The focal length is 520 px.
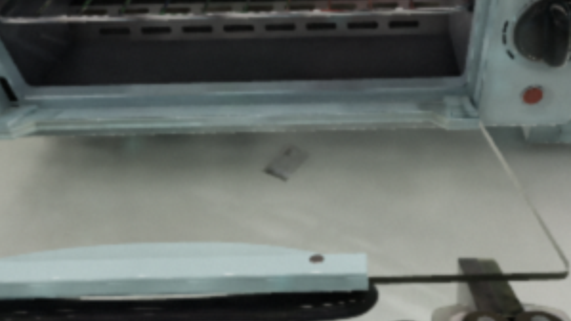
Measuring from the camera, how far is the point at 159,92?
28.9 centimetres

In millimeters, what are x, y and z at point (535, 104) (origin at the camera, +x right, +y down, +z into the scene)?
(133, -30, 255)

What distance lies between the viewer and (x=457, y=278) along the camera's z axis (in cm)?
14.0

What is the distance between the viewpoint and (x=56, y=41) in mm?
334

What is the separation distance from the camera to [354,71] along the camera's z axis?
0.971 feet

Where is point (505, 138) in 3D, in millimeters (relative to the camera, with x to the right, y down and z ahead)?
(135, -13, 299)

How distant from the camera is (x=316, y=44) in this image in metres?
0.319

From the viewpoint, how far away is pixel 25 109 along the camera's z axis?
0.959 ft

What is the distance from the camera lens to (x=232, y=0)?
1.084 feet

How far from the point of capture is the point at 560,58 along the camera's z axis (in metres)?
0.215

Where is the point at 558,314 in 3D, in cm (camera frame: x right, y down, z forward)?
(7.1, 4.0, 12.6)

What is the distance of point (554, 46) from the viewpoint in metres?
0.212

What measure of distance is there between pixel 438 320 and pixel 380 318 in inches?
4.20

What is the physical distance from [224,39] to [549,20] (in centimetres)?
19.7
